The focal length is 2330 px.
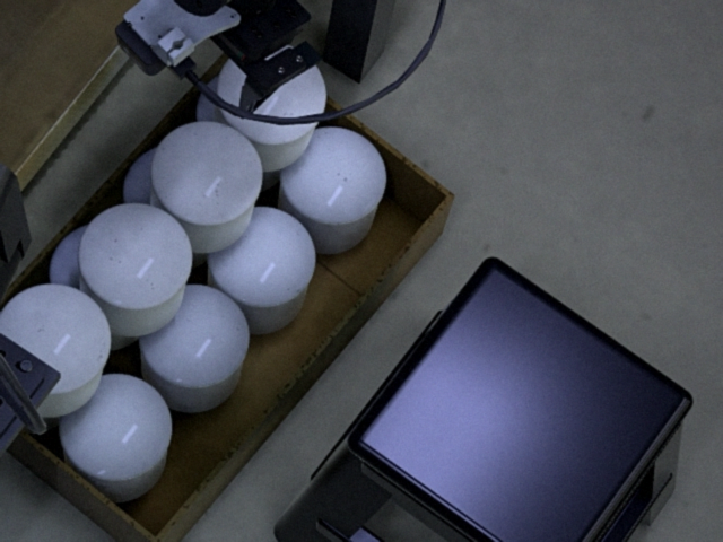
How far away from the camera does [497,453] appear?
1775 mm

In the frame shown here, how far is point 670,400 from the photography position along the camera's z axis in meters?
1.805

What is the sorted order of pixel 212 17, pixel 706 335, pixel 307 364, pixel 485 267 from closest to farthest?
pixel 212 17 < pixel 485 267 < pixel 307 364 < pixel 706 335

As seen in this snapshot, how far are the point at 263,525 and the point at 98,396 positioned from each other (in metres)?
0.188

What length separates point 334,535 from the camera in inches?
74.95

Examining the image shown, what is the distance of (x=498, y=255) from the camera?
2.109 m

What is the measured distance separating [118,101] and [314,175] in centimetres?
22.5

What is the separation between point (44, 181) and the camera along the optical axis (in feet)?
6.866

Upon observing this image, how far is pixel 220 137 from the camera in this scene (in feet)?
6.328

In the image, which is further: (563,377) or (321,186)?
(321,186)

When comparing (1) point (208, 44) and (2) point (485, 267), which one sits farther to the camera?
(1) point (208, 44)

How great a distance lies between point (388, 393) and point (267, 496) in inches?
10.28

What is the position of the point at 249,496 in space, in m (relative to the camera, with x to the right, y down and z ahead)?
(-0.097, 0.194, 2.003)

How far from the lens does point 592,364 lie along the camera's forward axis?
1810 millimetres

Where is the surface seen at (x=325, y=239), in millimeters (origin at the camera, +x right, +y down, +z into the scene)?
(-31, -27, 2052)

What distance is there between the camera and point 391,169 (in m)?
2.065

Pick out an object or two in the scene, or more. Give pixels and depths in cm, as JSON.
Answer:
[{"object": "stool", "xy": [552, 453], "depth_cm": 178.0}]

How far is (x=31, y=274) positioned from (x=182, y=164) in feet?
0.559
